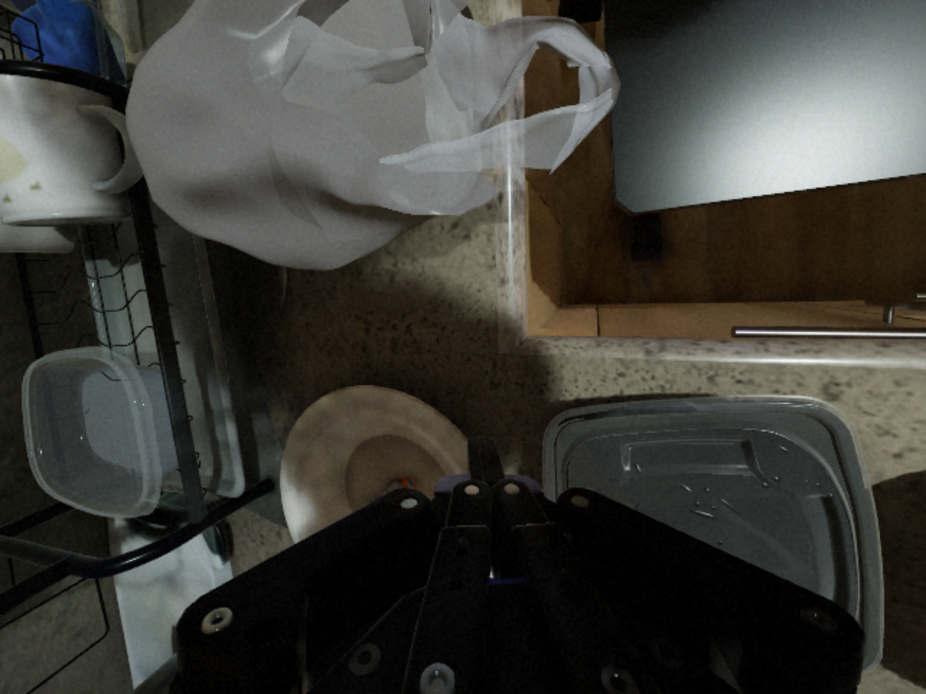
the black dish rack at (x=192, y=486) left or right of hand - Left
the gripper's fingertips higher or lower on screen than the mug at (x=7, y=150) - Lower
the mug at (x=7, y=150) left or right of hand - Left
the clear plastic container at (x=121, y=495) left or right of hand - Left
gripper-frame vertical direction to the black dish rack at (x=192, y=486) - Down
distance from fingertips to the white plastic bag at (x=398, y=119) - 28.7 cm
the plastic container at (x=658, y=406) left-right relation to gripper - Right
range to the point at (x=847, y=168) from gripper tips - 28.8 cm
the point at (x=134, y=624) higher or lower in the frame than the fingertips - Lower
